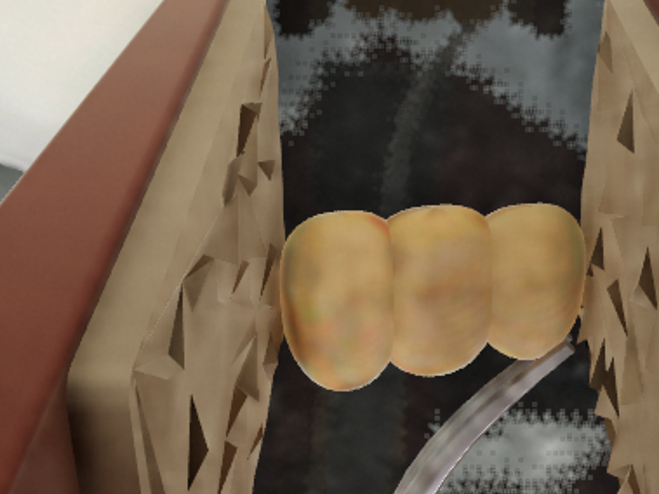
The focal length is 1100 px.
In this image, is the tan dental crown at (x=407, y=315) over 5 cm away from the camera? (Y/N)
Y

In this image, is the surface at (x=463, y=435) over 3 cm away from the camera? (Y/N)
Y

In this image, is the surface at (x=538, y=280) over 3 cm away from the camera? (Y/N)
Y

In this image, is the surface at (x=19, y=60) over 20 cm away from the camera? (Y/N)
N

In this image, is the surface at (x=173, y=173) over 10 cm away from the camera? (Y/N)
N

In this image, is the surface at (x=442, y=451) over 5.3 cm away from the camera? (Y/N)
Y

